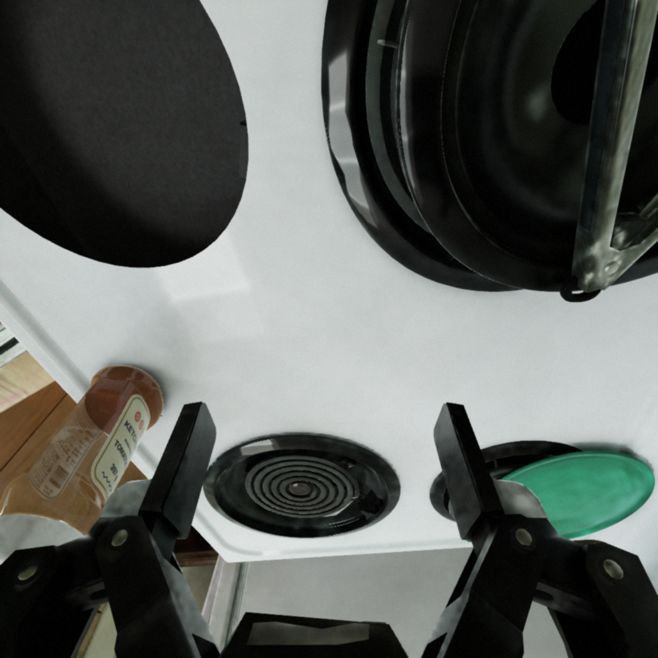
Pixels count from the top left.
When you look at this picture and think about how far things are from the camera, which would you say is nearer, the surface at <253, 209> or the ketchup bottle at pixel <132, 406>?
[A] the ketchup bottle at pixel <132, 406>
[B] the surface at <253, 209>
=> B
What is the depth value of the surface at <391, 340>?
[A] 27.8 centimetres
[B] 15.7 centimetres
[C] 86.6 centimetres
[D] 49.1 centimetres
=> A
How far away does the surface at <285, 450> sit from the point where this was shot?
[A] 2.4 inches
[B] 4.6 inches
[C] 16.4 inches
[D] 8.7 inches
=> C
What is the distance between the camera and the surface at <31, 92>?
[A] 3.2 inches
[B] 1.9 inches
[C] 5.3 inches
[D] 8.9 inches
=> D
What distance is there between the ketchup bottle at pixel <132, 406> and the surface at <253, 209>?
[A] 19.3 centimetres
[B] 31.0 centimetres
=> A
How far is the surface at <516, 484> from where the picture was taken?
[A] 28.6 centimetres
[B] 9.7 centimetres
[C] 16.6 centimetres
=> B
